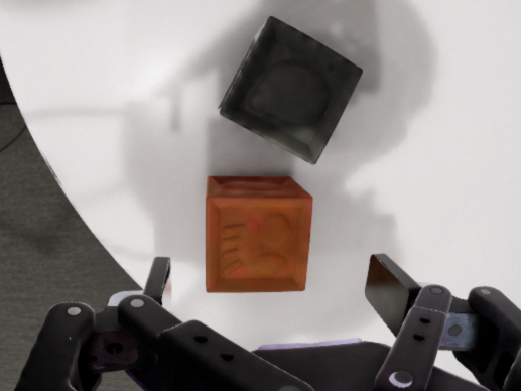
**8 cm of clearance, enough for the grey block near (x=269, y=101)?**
yes

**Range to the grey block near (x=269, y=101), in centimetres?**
Around 18 cm.

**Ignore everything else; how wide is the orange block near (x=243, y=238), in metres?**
Around 0.05 m across.

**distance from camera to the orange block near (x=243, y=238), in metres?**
I'd estimate 0.19 m.

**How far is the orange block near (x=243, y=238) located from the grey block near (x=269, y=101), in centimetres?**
Approximately 7 cm.

